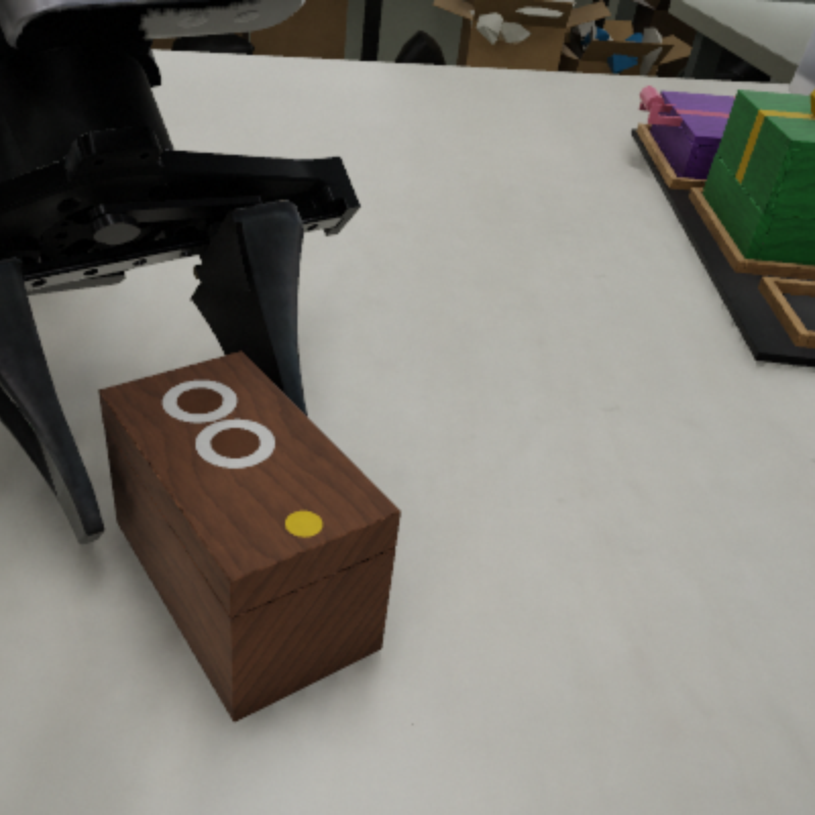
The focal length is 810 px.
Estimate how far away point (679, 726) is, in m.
0.193
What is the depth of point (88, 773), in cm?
17.7
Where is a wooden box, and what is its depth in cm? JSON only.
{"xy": [259, 516], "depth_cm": 17.5}
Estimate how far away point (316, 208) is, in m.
0.268
